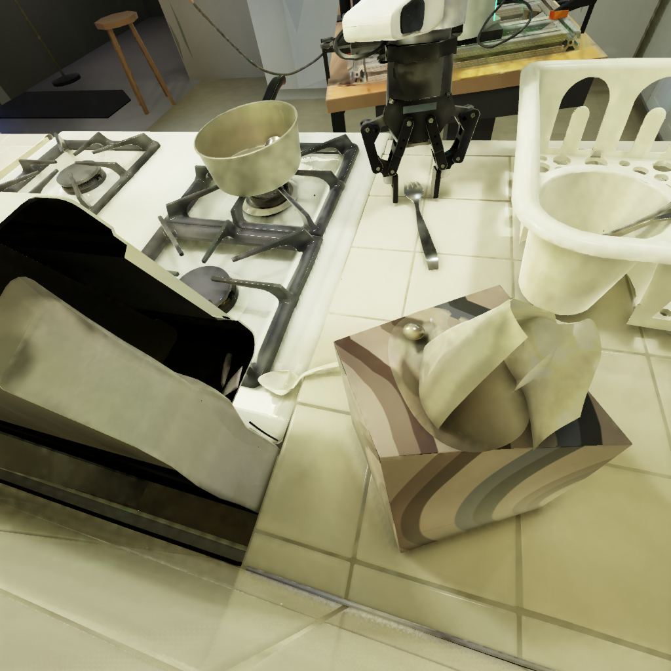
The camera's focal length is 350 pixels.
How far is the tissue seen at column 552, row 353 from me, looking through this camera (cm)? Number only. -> 14.2
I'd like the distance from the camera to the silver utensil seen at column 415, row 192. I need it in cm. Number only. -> 47.2
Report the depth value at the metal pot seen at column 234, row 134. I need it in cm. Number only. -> 55.7
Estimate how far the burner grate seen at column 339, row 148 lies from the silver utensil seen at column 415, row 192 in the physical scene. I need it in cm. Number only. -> 18.7
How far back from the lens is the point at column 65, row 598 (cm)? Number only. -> 7.4
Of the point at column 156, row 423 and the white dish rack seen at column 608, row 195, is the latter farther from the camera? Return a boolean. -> true
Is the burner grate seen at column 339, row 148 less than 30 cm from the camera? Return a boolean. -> false
